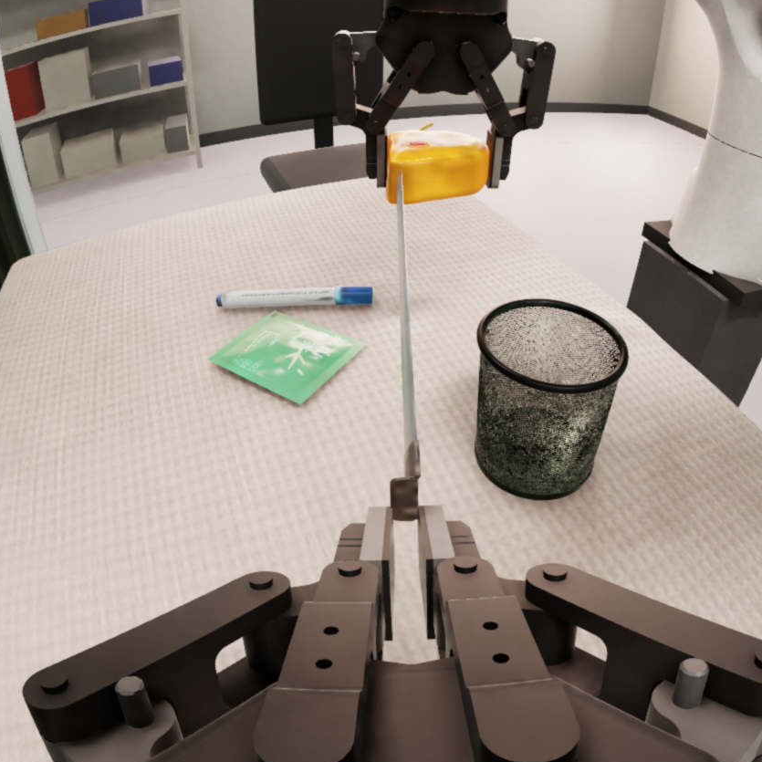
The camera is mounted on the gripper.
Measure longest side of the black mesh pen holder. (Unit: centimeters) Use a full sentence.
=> At full length, the black mesh pen holder measures close to 12.1 cm.
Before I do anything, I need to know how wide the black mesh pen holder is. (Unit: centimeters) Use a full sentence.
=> The width of the black mesh pen holder is 7.6 cm.
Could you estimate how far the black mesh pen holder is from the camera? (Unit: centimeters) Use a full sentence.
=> The camera is separated from the black mesh pen holder by 35.2 cm.
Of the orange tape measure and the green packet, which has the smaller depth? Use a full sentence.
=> Of the orange tape measure and the green packet, the camera is closer to the orange tape measure.
